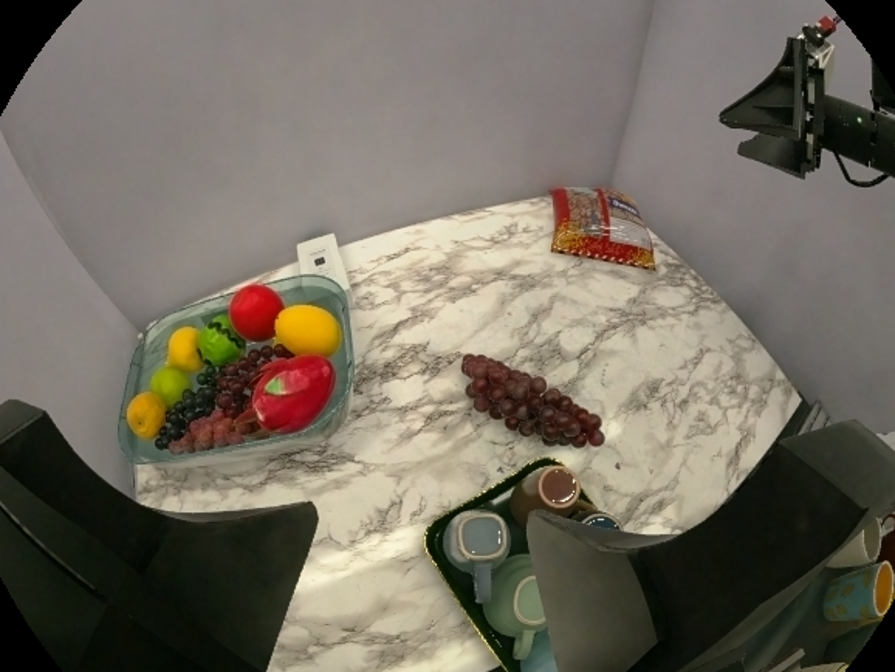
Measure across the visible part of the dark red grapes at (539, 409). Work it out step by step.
Physical span ≈ 17.5 cm
Edge pixels: (472, 381), (605, 436)
Span in the image = √((605 − 472)² + (436 − 381)²) = 144 px
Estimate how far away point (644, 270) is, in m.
0.616
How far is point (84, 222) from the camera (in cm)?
32.4
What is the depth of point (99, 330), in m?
0.401
